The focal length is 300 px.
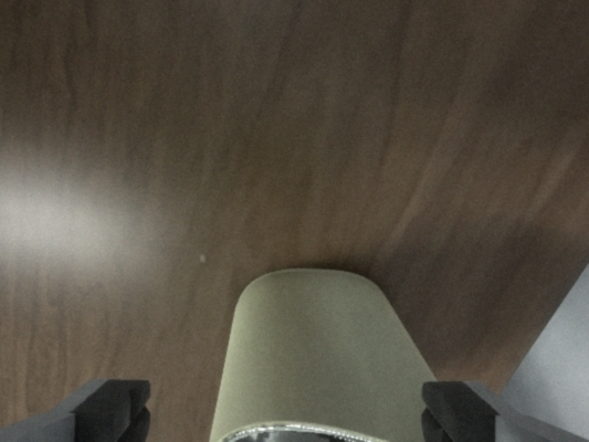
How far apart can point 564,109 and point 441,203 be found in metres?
0.103

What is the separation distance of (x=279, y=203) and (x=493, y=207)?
16.7cm

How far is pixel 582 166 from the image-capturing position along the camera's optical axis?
225 mm

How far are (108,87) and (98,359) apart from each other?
0.233 metres

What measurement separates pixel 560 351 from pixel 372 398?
1.086 ft

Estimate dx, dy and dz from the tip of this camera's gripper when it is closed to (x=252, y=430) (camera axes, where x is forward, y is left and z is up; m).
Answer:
(0.047, 0.016, -0.041)

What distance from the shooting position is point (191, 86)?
202 mm

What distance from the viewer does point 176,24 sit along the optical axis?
191 mm

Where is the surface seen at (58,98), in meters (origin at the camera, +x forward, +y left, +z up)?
(0.202, 0.162, 0.084)

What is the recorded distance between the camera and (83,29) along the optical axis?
19.0 centimetres

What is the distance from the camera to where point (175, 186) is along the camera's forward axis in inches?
8.75

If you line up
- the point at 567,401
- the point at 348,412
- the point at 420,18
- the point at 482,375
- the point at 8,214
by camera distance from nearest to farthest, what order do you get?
the point at 348,412 < the point at 420,18 < the point at 8,214 < the point at 482,375 < the point at 567,401

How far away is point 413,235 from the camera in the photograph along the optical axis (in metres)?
0.239

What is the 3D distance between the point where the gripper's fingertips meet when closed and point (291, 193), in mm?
160

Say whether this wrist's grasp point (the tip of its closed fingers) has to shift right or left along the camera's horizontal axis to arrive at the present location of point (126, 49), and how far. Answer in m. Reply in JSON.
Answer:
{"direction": "left", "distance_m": 0.108}

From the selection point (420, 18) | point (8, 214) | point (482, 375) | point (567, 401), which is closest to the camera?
point (420, 18)

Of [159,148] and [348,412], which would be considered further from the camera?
[159,148]

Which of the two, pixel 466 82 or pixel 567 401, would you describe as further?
pixel 567 401

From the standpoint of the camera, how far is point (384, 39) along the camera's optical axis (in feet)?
0.644

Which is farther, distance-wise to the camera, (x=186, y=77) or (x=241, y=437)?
(x=186, y=77)

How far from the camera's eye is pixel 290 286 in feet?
0.717

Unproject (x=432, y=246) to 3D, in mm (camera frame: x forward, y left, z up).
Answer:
(242, -112, -21)

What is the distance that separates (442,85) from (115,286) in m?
0.295

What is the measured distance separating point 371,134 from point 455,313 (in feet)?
0.571

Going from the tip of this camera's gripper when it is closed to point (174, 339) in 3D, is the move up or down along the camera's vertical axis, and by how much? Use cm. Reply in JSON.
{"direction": "down", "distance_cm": 5.5}

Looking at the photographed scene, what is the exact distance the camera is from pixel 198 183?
0.729 feet

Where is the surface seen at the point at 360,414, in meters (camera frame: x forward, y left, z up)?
(0.125, -0.028, -0.082)
